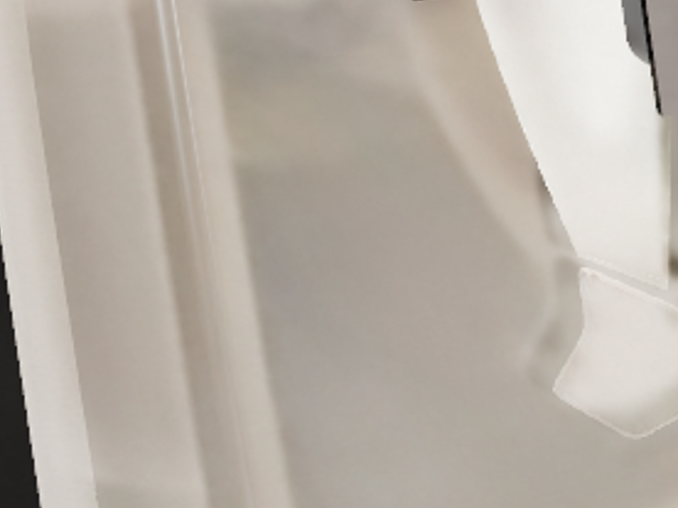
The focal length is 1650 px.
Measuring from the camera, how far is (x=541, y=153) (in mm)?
236

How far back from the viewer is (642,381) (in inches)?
9.22

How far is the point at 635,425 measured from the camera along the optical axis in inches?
9.20

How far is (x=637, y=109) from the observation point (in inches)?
9.28

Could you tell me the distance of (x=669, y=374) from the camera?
0.768 ft

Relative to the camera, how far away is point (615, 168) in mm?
236

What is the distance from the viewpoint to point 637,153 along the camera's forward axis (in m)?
0.236
